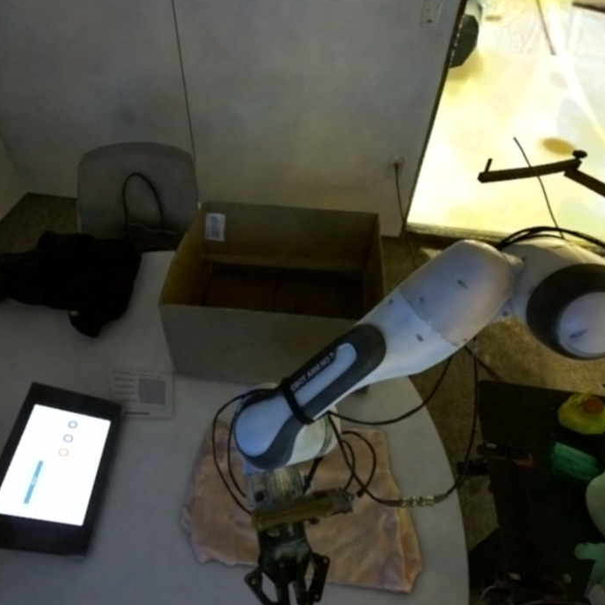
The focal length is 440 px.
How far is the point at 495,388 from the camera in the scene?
107.8 cm

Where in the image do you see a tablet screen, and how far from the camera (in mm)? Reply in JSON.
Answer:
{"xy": [64, 495], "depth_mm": 832}

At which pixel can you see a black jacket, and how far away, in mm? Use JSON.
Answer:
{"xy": [72, 278], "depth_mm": 1057}

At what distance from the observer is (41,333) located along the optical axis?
1.127 meters

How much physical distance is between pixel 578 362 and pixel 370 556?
1.644 metres

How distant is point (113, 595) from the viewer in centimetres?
77.9

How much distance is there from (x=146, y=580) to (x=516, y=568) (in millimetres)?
650

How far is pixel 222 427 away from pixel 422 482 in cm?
42.7

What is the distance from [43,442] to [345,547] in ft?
2.015

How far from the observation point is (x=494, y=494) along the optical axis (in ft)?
3.054

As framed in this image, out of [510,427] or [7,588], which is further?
[510,427]

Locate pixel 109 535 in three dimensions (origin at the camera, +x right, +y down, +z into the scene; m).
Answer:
(-0.366, 0.436, 0.838)

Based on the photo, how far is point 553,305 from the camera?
18.84 inches

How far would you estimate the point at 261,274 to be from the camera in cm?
129.8

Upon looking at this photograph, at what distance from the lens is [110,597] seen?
0.778 m

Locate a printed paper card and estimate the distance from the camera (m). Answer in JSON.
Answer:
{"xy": [150, 390], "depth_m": 1.036}

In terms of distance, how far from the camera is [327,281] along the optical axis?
4.225 feet

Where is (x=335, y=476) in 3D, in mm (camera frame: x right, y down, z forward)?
(62, 349, 932)

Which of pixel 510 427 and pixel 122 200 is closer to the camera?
pixel 510 427

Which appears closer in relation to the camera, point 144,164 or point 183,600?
point 183,600

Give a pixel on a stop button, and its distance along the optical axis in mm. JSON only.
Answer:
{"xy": [588, 410], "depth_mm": 958}
